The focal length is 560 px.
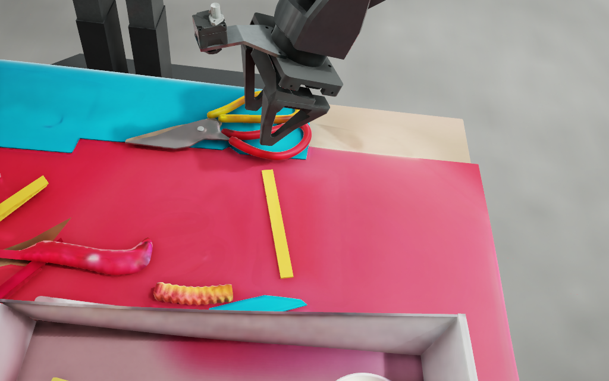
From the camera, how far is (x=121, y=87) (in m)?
0.700

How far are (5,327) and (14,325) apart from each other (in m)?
0.017

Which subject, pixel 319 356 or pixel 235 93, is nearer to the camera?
pixel 319 356

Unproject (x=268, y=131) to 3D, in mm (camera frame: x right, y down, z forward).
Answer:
(-36, -59, 564)

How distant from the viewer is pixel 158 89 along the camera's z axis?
0.704 meters

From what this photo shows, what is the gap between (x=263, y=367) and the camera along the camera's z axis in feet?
1.611

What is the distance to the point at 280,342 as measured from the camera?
19.65 inches

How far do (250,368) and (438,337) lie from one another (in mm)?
164

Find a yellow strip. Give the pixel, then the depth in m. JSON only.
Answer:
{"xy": [269, 181], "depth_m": 0.626}

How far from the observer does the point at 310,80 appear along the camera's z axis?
20.00 inches

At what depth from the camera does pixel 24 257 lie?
529 mm

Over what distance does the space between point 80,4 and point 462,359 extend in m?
0.892

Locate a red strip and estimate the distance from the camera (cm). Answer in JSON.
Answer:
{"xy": [29, 269], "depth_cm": 52.5}

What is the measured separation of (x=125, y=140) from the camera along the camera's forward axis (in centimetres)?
63.9

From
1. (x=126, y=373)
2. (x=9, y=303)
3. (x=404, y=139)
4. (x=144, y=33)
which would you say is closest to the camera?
(x=9, y=303)

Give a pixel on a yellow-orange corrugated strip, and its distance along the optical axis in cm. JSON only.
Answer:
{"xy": [168, 289], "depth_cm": 52.0}

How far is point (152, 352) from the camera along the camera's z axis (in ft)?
1.607

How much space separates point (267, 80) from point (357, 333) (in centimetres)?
23.9

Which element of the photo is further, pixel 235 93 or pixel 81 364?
pixel 235 93

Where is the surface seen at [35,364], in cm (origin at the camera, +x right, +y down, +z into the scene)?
(-22.5, 14.6, 47.3)
